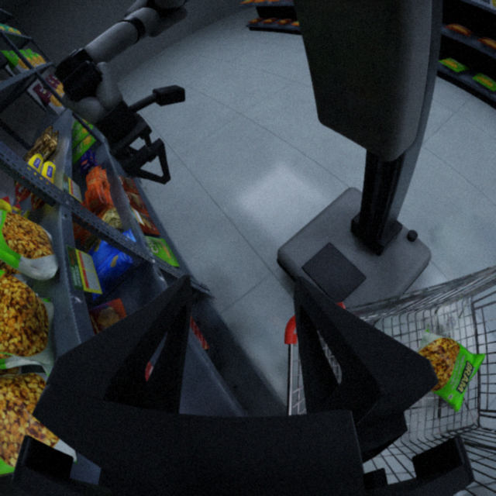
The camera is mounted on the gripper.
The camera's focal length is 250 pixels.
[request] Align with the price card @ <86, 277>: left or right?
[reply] left
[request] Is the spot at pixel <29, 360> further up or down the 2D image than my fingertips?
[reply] down
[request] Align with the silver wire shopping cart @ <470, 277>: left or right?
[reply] right
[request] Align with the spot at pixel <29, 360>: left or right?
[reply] left
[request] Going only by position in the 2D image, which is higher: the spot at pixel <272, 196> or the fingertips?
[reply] the spot at pixel <272, 196>
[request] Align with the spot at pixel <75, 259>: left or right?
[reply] left
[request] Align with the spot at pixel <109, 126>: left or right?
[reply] left
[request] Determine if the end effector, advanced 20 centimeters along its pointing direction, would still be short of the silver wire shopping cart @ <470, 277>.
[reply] no
